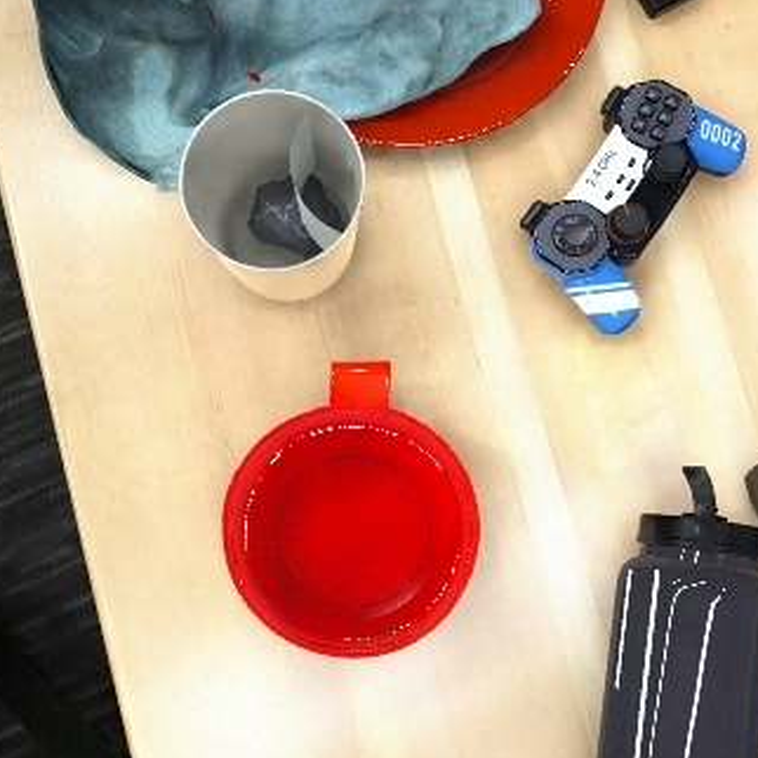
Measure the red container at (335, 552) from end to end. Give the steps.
Physical size: about 13.9 cm
Edges: (263, 623), (439, 436)
Apparent size = sqrt((439 - 263)^2 + (623 - 436)^2) = 257 px
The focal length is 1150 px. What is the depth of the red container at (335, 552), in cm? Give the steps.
Distance from the camera = focal length * physical size / apparent size = 1150 * 13.9 / 257 = 62.2 cm
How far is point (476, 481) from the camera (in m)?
0.704
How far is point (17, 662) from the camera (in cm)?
153.7
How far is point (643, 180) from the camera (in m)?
0.693
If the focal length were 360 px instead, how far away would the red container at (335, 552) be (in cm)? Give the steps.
Distance from the camera = focal length * physical size / apparent size = 360 * 13.9 / 257 = 19.5 cm
